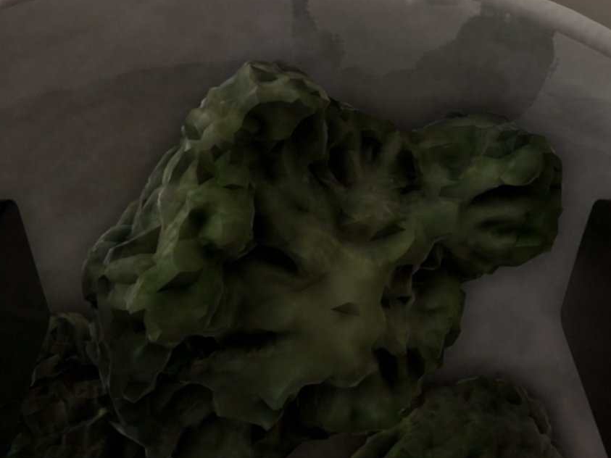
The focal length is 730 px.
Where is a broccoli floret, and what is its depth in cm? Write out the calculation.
Location: (248, 290)
Opposite edges: (142, 446), (414, 129)
Span in the image = √((414 − 142)² + (446 − 129)²) = 418 px
Actual span ≈ 5.5 cm
Depth = focal length × actual span / span in the image = 730 × 5.5 / 418 = 9.6 cm
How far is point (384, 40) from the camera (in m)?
0.104
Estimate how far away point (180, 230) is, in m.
0.081
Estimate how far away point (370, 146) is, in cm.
10.0
